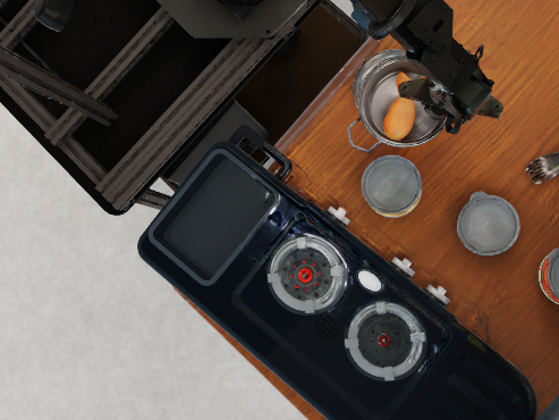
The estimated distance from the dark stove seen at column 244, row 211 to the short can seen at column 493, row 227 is 28.7 cm.
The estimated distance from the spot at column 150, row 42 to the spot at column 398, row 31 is 44.8 cm.
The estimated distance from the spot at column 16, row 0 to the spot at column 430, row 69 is 66.7 cm.
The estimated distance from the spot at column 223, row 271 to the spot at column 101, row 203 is 21.5 cm.
